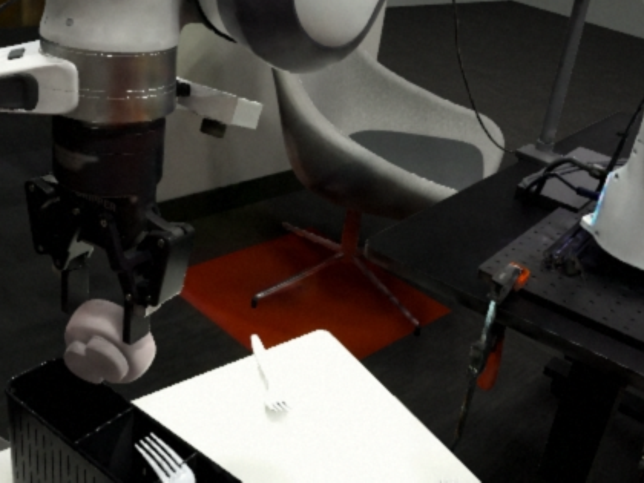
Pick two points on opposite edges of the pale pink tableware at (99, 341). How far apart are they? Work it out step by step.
Physical size ≈ 7.0 cm
Edges: (65, 341), (153, 341)
Size in the image = 153 − 65 = 88 px
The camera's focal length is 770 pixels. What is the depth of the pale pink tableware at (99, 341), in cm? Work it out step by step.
Depth = focal length × physical size / size in the image = 770 × 7.0 / 88 = 61.2 cm
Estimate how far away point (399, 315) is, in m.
2.236
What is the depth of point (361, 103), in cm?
244.0
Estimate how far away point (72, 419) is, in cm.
68.2
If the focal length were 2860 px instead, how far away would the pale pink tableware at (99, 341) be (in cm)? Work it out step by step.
Depth = focal length × physical size / size in the image = 2860 × 7.0 / 88 = 227.5 cm
